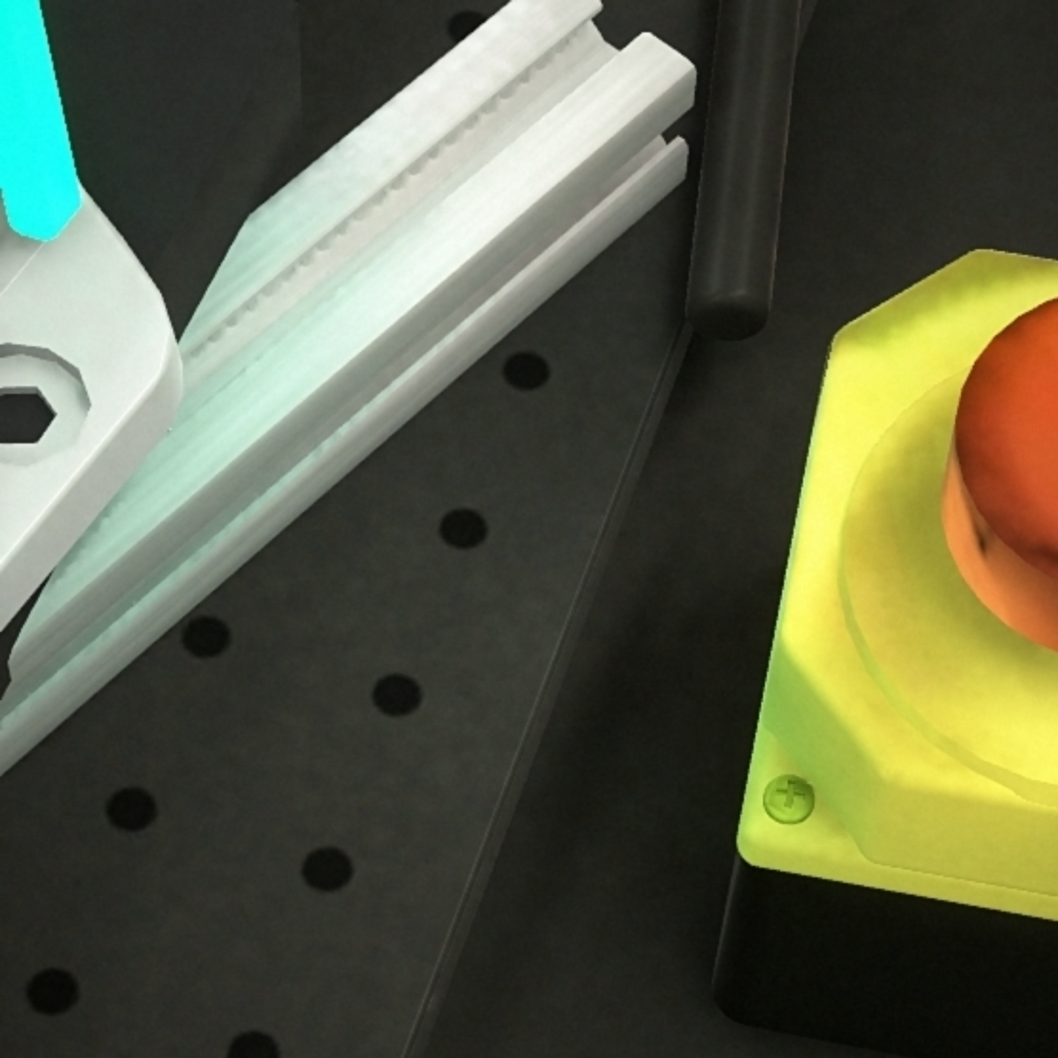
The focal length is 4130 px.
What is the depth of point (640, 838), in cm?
52.6
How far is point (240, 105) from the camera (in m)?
0.504
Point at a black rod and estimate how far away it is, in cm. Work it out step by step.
Position in the image: (737, 313)
Edges: (702, 164), (783, 173)
Apparent size = √((783 - 702)² + (173 - 164)²) = 81 px
Real size ≈ 1.1 cm
Depth = focal length × real size / apparent size = 4130 × 1.1 / 81 = 56.1 cm
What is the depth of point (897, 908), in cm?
47.9
